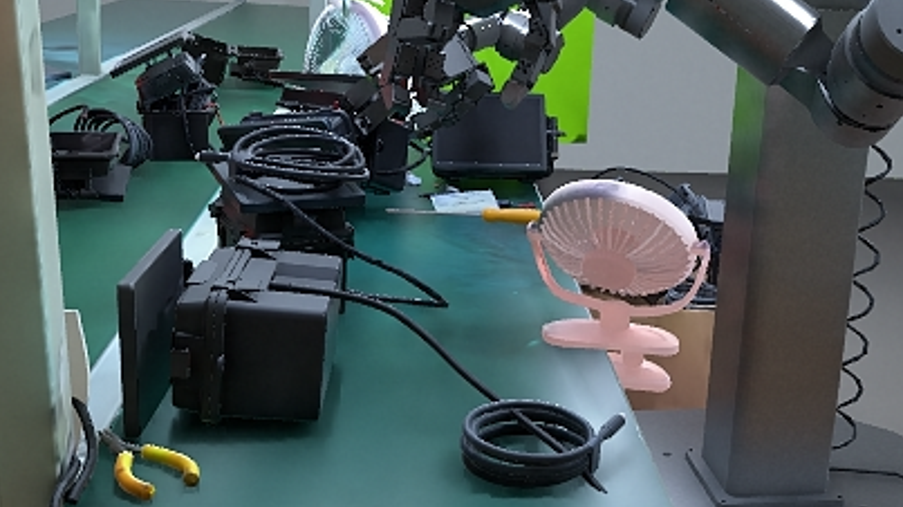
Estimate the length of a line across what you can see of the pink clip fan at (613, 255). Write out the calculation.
Real size: about 16.3 cm
Edge pixels: (585, 347), (635, 186)
Apparent size = sqrt((635 - 585)^2 + (347 - 186)^2) = 169 px
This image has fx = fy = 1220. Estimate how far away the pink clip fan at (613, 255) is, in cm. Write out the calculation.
Distance = focal length * real size / apparent size = 1220 * 16.3 / 169 = 117.7 cm
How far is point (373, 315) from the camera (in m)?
1.20
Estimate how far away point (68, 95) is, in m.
2.34
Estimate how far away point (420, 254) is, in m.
1.43
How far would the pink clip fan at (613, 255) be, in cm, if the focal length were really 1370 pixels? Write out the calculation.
Distance = focal length * real size / apparent size = 1370 * 16.3 / 169 = 132.1 cm
